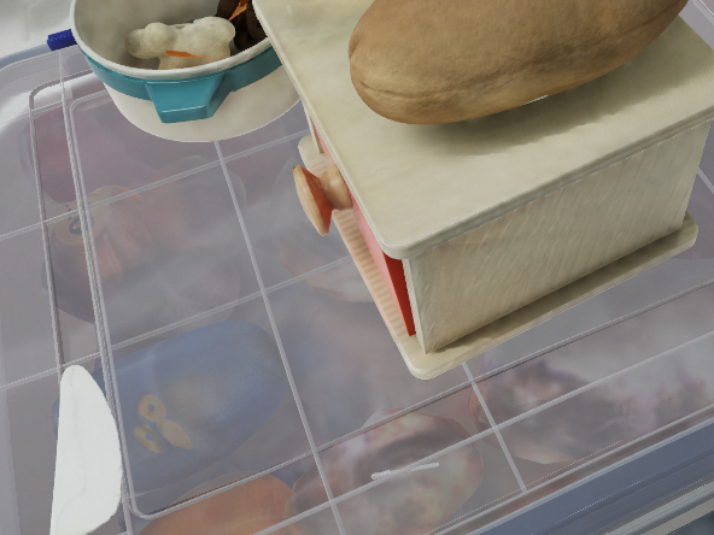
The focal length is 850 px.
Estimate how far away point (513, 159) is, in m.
0.303
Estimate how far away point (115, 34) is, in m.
0.483
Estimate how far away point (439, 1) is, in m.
0.272
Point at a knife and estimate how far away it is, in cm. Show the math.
Position in the image: (78, 504)
Opposite edges: (56, 449), (121, 454)
Size in the image = sqrt((121 - 56)^2 + (454 - 449)^2) = 65 px
Physical size: about 2.7 cm
Distance = focal length * physical size / size in the image = 850 * 2.7 / 65 = 35.3 cm
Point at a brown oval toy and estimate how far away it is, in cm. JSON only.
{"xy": [560, 5], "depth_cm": 27.9}
